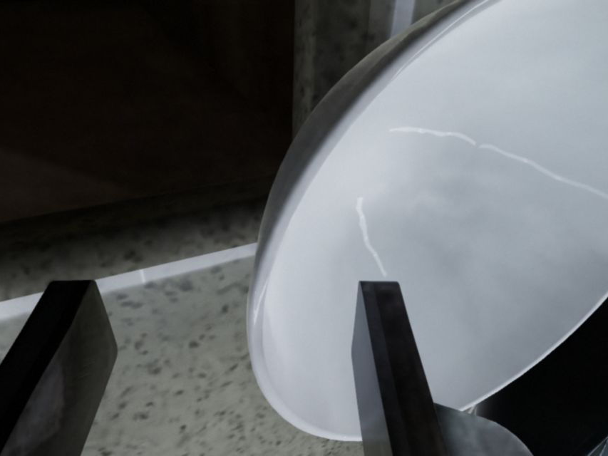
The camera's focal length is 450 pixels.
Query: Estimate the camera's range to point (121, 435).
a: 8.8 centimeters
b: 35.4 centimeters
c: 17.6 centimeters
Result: c: 17.6 centimeters
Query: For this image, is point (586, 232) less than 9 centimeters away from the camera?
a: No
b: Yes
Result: a: No
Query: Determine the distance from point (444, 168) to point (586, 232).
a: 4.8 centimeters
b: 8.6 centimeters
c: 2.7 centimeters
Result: a: 4.8 centimeters
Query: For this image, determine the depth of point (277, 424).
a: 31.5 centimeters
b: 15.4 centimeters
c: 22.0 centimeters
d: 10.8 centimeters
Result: c: 22.0 centimeters
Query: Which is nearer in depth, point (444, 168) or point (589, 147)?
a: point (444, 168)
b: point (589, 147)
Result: b: point (589, 147)
